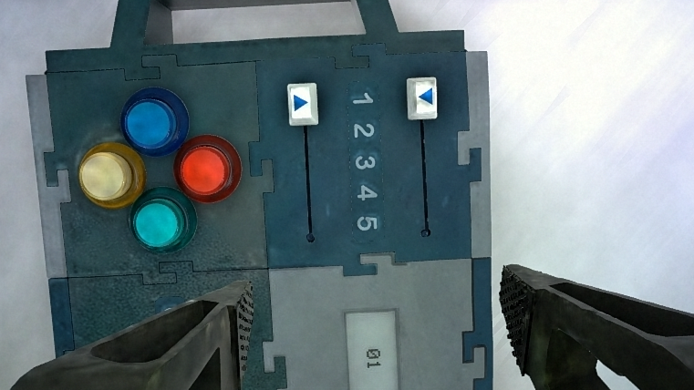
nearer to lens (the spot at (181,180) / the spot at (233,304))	the spot at (233,304)
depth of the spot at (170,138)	25 cm
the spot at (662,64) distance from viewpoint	35 cm
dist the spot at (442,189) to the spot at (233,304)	16 cm
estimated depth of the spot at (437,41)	26 cm
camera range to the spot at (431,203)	26 cm
